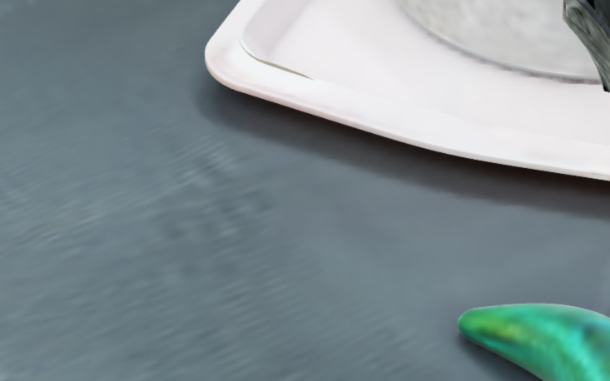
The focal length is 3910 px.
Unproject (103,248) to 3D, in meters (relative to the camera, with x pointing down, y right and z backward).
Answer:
(0.014, -0.049, -0.946)

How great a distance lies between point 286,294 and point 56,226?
64 mm

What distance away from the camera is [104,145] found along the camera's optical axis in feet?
3.226

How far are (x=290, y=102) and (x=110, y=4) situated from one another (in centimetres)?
8.3

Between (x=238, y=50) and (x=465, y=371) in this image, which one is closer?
(x=465, y=371)

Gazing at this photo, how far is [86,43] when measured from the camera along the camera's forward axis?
102.4 cm

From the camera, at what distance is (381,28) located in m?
1.023

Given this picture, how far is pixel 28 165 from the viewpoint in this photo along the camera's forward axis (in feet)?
3.203

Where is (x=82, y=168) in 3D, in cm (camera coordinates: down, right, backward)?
(-0.6, -5.5, -97.5)

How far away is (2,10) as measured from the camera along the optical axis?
1039 millimetres

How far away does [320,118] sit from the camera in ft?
3.253

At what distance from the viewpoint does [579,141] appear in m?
0.959

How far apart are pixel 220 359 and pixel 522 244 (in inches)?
3.33

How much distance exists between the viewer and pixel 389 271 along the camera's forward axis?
3.067 feet

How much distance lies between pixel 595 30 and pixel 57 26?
24.8 cm

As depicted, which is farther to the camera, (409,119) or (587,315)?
(409,119)

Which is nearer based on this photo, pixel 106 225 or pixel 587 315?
pixel 587 315
